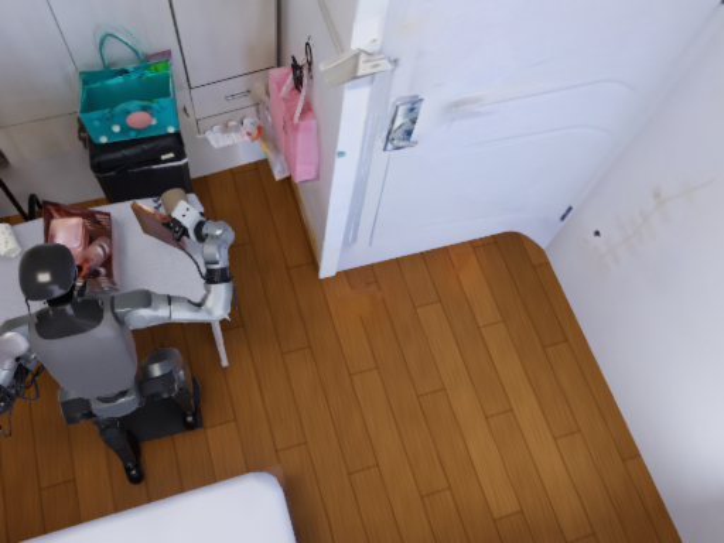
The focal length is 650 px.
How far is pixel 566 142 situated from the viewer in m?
2.431

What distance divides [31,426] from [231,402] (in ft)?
2.398

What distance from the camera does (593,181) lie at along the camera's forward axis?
2.531 m

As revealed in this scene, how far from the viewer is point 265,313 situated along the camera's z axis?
8.963 ft

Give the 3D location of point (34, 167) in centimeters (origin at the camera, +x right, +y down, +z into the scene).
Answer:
(-128.6, -40.8, 256.9)

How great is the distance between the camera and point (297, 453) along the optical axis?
250.2cm

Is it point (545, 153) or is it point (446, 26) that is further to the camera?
point (545, 153)

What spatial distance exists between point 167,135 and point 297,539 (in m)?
1.455

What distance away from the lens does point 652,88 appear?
82.32 inches

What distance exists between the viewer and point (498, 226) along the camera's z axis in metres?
2.965

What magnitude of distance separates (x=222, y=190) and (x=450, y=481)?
62.60 inches

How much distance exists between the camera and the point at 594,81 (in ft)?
6.956

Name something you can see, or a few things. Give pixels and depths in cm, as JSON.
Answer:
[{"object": "teal handbag", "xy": [153, 109], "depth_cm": 220.2}, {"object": "pink bag", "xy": [304, 164], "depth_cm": 232.7}]

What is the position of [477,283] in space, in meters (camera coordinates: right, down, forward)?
(0.512, 0.053, 2.907)

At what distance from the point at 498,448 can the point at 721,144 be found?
1.375 meters

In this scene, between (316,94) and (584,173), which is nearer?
(316,94)

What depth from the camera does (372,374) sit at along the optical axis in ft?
8.765

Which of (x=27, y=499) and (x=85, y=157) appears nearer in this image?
(x=27, y=499)
